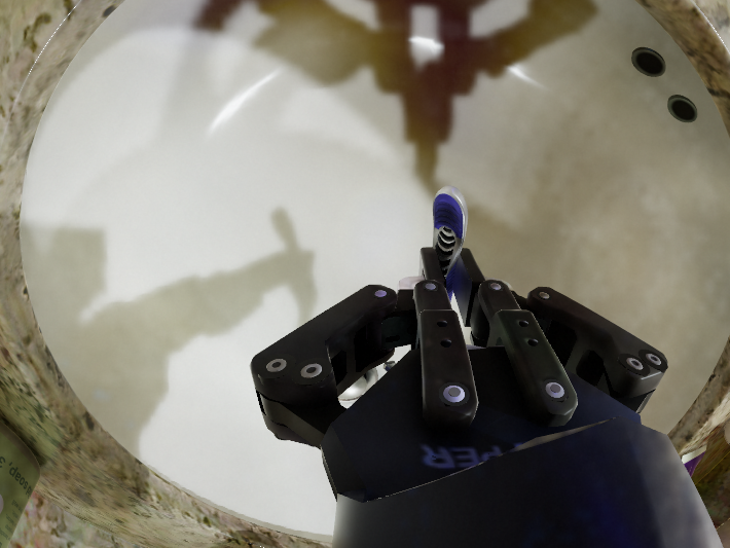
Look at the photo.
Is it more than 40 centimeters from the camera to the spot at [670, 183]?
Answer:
nope
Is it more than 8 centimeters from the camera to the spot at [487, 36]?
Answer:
yep
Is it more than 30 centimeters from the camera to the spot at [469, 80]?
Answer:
nope
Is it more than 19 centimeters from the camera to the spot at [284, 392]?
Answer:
nope
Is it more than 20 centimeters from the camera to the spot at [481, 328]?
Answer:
nope
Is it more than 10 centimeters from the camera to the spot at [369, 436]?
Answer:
nope
